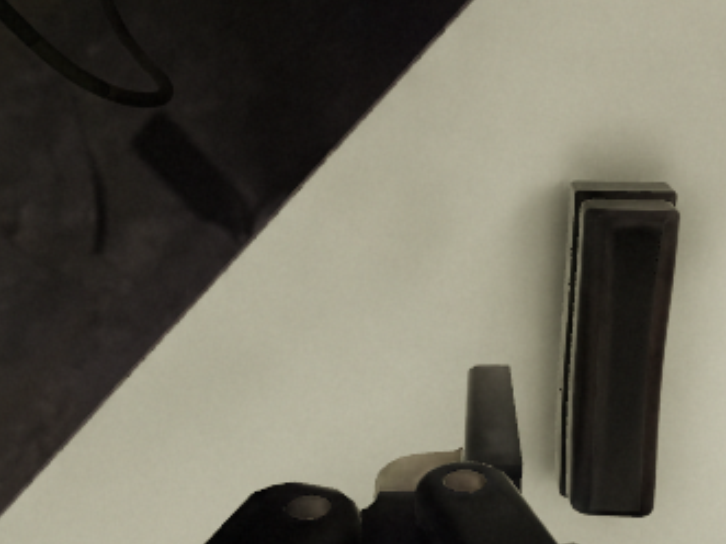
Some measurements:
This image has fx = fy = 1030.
distance camera to the surface at (393,341): 218 millimetres
extra camera distance the surface at (95,49) compared to the black rectangular block seen at (626,400): 791 millimetres
the surface at (132,27) depth (from camera): 976 millimetres
3D distance between the surface at (95,321) and the black rectangular block seen at (626,400): 927 millimetres
viewer distance to the surface at (95,321): 1064 millimetres
